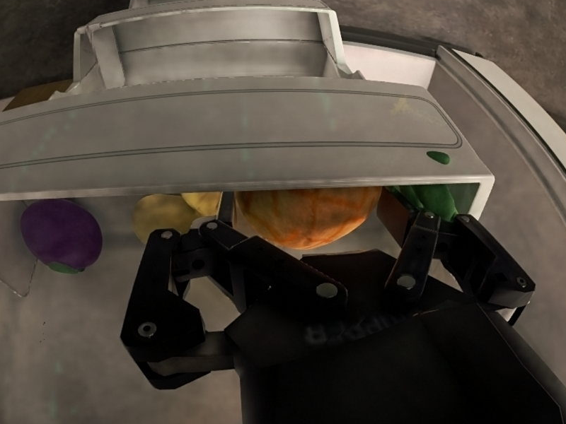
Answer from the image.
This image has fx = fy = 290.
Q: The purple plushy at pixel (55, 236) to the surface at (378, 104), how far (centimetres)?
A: 25
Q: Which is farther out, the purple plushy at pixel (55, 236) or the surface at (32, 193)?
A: purple plushy at pixel (55, 236)
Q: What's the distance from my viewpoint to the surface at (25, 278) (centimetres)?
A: 19
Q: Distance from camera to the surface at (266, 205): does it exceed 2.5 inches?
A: yes
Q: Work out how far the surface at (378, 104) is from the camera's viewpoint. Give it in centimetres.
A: 15
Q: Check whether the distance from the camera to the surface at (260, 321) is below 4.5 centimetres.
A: no
